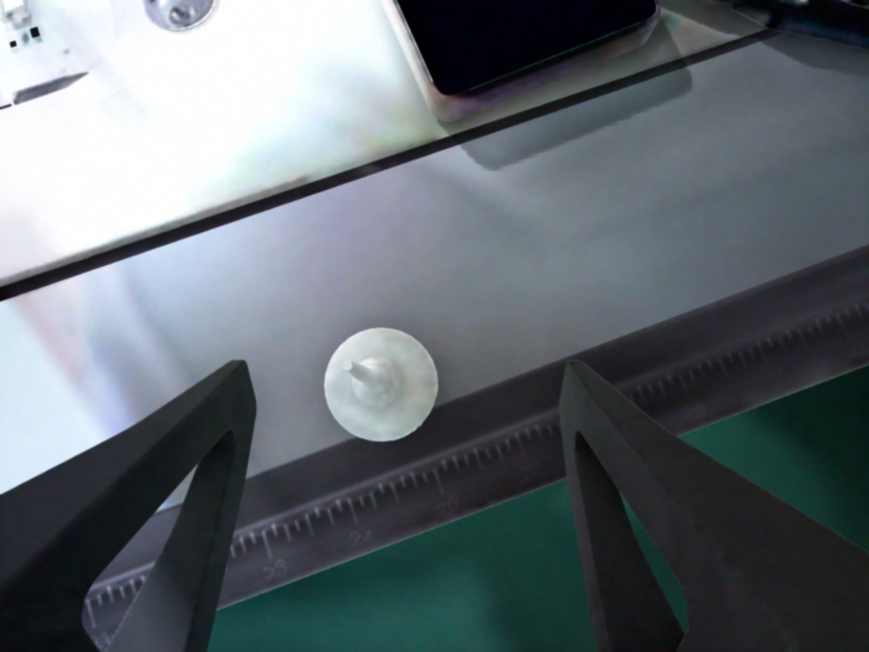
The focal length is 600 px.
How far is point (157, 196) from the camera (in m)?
0.183
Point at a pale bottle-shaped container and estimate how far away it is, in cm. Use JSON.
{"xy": [351, 409], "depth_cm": 12.3}
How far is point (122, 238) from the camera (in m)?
0.181
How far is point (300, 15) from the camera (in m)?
0.192
